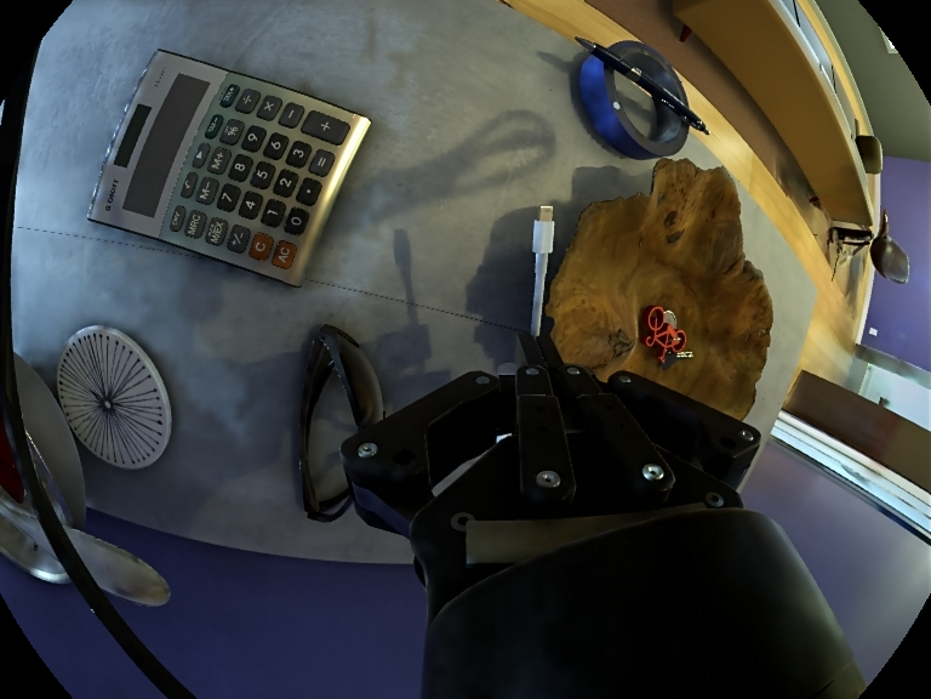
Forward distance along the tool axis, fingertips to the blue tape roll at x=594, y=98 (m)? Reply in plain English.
The forward distance from the fingertips along the gripper's axis to the blue tape roll at x=594, y=98 is 0.096 meters.

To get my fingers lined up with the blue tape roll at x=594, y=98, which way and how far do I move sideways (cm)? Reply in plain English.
Measured sideways from the fingers, the position of the blue tape roll at x=594, y=98 is 5.6 centimeters to the right.

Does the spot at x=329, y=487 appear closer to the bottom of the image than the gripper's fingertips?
Yes.

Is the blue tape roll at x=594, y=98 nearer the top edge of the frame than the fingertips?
Yes.

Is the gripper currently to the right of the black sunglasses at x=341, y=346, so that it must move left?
yes

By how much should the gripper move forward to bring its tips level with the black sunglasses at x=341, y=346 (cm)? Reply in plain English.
Along where the gripper points, the separation between its tips and the black sunglasses at x=341, y=346 is 1.7 centimeters.

